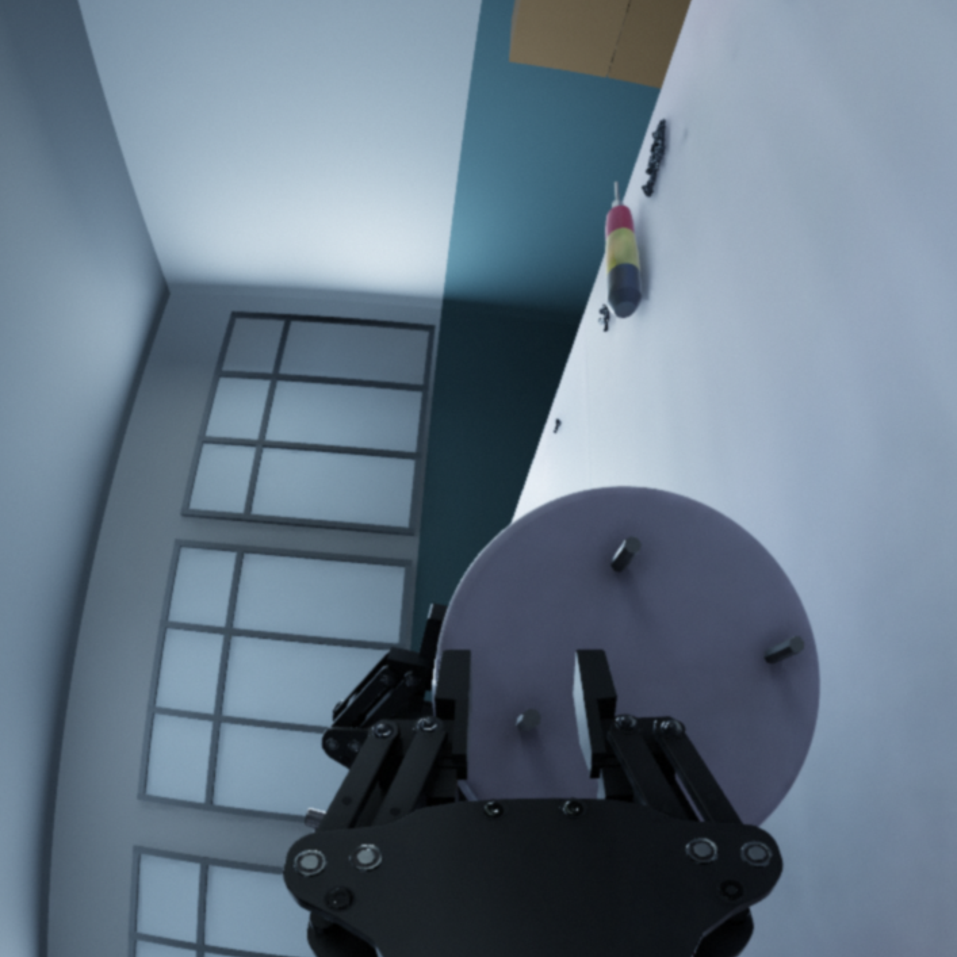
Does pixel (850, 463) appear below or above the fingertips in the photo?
Above

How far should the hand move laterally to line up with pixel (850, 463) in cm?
17.4 centimetres to the right

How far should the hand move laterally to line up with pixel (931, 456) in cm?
18.1 centimetres to the right

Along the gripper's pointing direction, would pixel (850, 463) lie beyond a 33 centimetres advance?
No

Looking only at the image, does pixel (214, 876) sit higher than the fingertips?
No

